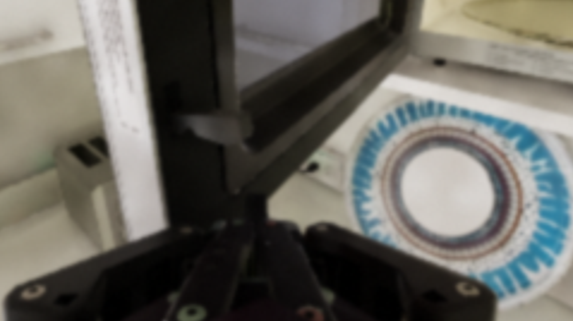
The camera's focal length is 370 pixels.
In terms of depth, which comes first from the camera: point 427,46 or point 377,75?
point 377,75
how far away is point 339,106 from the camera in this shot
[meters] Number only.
0.290
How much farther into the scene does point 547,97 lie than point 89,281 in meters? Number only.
0.284
